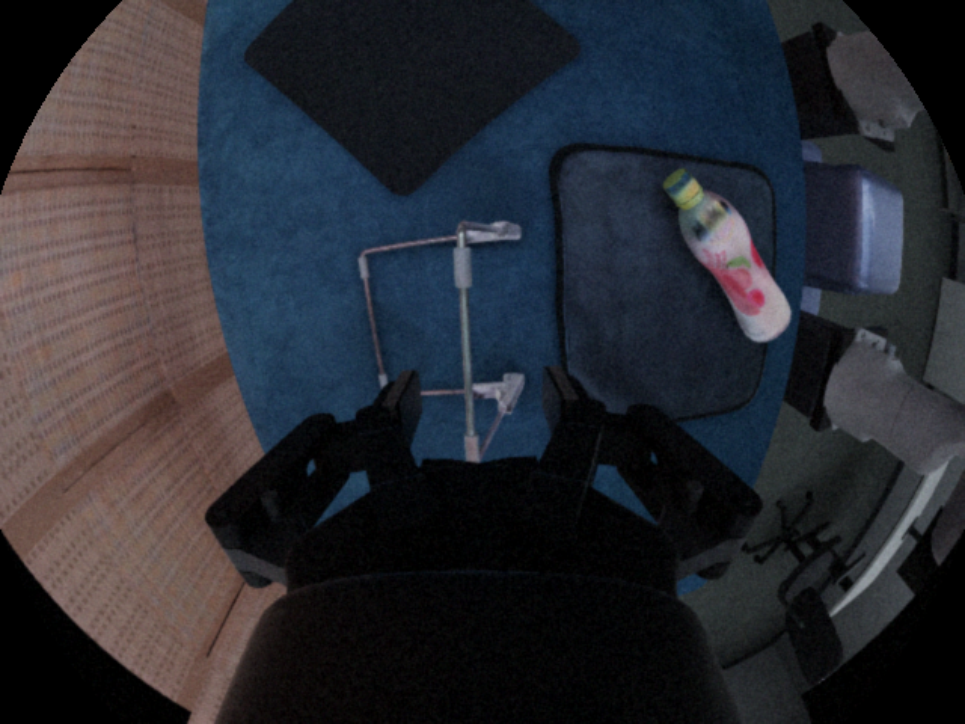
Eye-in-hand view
Estimate how far pixel (254, 139) sits to the left or right of the gripper tips. [meters]
Should be 0.235 metres to the left.

What is the projected distance from the fingertips to pixel (517, 41) along the approach direction? [meters]
Approx. 0.183 metres.

Along the approach axis only, how far from the fingertips to pixel (338, 124)? [meters]
0.179 metres ahead.

What's the range from the camera to pixel (254, 139)? [meters]
Pixel (254, 139) sits about 0.258 metres away.

